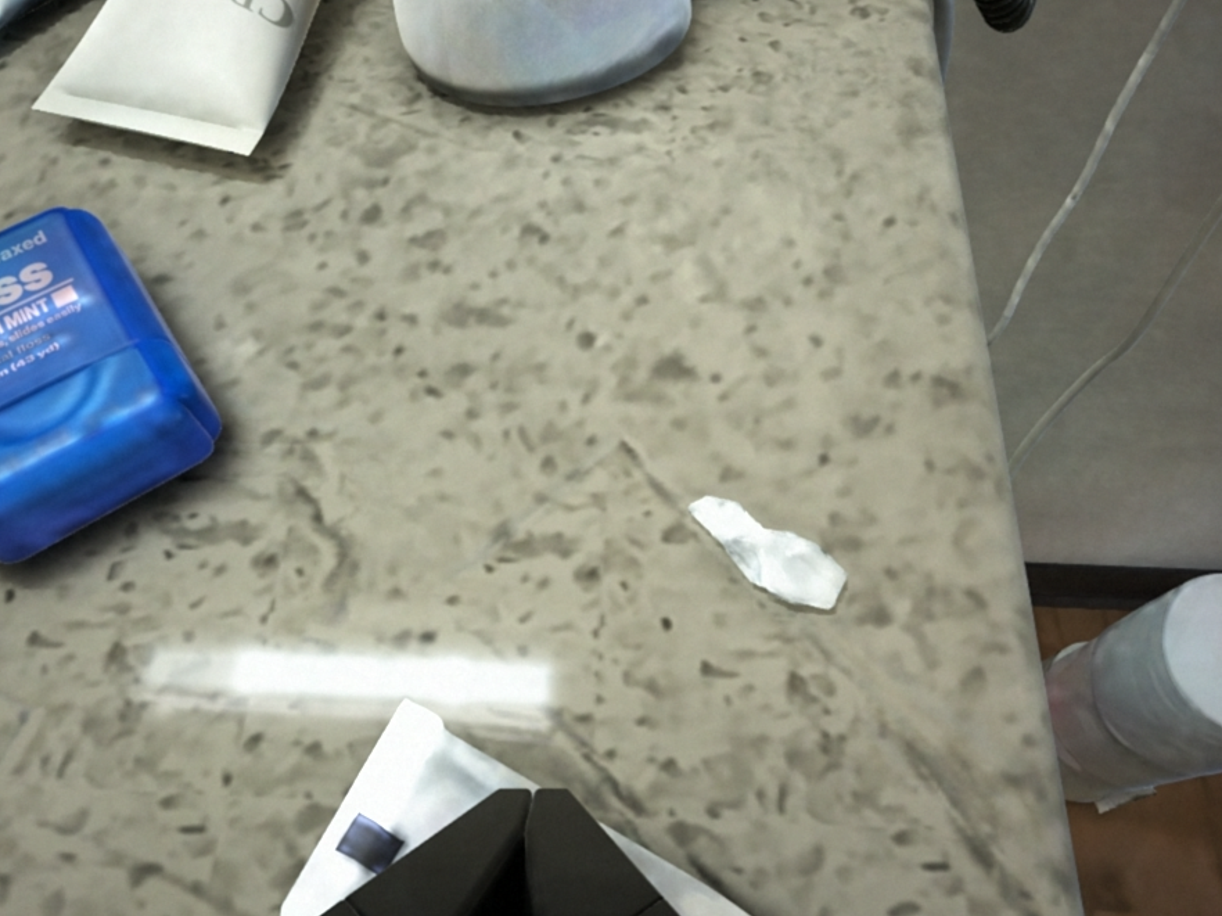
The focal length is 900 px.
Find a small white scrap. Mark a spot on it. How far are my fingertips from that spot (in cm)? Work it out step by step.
Where the fingertips would meet: pixel (533, 833), depth ≈ 10.8 cm
Small white scrap: pixel (797, 567), depth ≈ 13.7 cm
Ahead = object depth - fingertip depth = 13.7 - 10.8 = 2.9 cm
Right of the fingertips ≈ 3.8 cm
Down from the fingertips ≈ -2.9 cm
Straight-line distance = √(ahead² + right² + down²) = √(2.9² + 3.8² + (-2.9)²) = 5.6 cm
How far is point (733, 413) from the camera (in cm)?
15.2
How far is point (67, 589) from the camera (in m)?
0.139
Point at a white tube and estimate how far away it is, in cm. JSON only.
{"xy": [204, 11], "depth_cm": 17.2}
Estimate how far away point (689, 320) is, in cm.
16.1
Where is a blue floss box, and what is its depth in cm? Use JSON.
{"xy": [6, 394], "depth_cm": 13.4}
